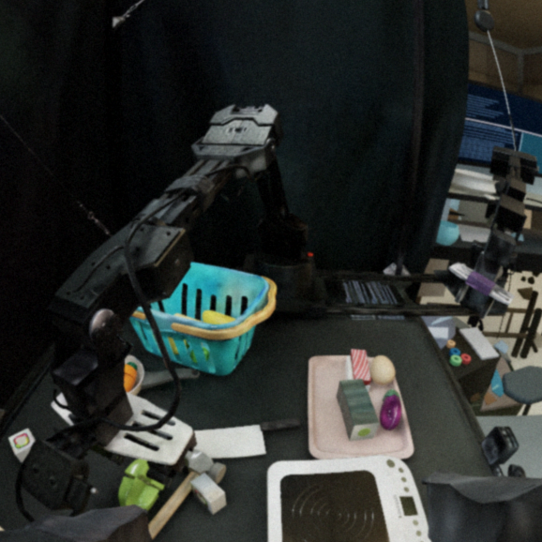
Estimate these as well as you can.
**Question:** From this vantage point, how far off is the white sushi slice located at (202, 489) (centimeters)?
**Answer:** 31.8 cm.

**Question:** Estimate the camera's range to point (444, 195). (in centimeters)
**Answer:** 90.2 cm.

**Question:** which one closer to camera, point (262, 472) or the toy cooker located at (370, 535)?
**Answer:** The toy cooker located at (370, 535).

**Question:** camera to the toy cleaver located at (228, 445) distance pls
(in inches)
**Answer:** 16.3 in.

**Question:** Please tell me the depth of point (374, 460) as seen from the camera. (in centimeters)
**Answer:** 36.3 cm.

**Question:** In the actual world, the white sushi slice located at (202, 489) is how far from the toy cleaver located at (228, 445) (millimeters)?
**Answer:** 97 mm.

